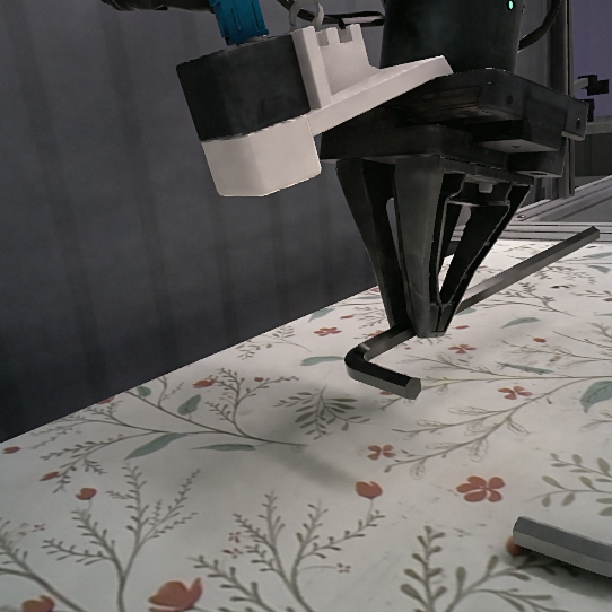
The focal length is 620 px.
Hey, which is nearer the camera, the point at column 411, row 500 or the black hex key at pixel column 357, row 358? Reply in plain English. In this photo, of the point at column 411, row 500 and the black hex key at pixel column 357, row 358, the one closer to the camera is the point at column 411, row 500.
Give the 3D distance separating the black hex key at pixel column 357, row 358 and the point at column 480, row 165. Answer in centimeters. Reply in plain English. The 3D distance between the black hex key at pixel column 357, row 358 and the point at column 480, row 165 comes to 9.0 cm.
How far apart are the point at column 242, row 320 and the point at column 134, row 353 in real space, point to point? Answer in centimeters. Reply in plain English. The real-world distance between the point at column 242, row 320 and the point at column 134, row 353 is approximately 9.6 cm.
